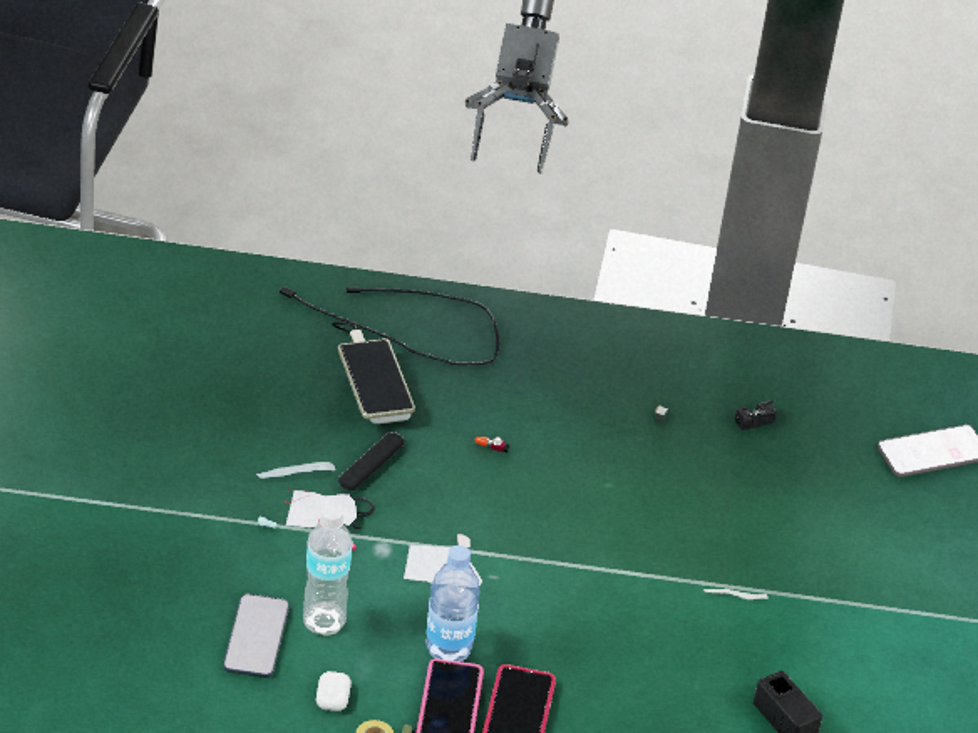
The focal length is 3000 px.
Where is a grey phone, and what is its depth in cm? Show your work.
Position in the image: (248, 648)
Edges: (232, 629), (281, 641)
Apparent span = sqrt((281 - 232)^2 + (641 - 629)^2) = 50 px
Physical span: about 7.2 cm
Distance = focal length * physical span / apparent span = 3000 * 7.2 / 50 = 432.0 cm
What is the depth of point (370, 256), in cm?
606.4
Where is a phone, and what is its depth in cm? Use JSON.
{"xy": [372, 372], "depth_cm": 462.3}
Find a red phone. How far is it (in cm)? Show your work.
Position in the image: (526, 691)
Edges: (489, 708), (546, 721)
Apparent span = sqrt((546 - 489)^2 + (721 - 708)^2) = 58 px
Physical span: about 8.3 cm
Distance = focal length * physical span / apparent span = 3000 * 8.3 / 58 = 429.3 cm
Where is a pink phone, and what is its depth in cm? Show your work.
Position in the image: (439, 707)
Edges: (422, 701), (477, 710)
Apparent span = sqrt((477 - 422)^2 + (710 - 701)^2) = 56 px
Physical span: about 7.8 cm
Distance = focal length * physical span / apparent span = 3000 * 7.8 / 56 = 417.9 cm
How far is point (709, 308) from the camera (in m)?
5.34
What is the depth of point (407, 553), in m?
4.41
